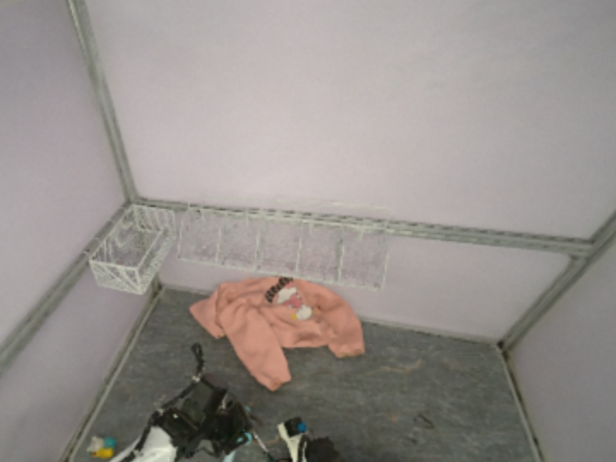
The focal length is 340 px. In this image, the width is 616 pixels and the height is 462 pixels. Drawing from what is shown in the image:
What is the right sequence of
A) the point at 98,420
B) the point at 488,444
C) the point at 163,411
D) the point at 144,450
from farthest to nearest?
the point at 488,444
the point at 98,420
the point at 163,411
the point at 144,450

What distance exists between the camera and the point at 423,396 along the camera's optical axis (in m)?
1.024

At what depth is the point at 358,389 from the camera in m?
1.005

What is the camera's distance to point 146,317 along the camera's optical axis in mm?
1082

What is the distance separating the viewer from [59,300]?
0.650 metres

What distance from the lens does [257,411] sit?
896 mm

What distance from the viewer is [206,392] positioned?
59.2 centimetres

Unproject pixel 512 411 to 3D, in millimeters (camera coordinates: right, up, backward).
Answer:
(509, -492, -1036)

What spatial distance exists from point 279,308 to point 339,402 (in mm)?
315

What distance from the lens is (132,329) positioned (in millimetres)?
1064

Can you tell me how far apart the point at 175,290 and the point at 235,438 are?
0.672 metres

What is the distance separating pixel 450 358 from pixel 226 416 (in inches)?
29.28

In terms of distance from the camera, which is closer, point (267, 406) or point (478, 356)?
point (267, 406)

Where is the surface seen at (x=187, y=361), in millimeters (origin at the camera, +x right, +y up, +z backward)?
(-387, -419, -971)

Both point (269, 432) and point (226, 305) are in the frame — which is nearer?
point (269, 432)

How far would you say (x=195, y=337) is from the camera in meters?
1.044

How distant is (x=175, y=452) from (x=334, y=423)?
0.519m

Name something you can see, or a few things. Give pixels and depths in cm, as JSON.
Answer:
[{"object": "white mesh basket", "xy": [117, 231], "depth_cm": 87.4}, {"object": "pink sweatshirt", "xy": [302, 303], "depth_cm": 110.6}]
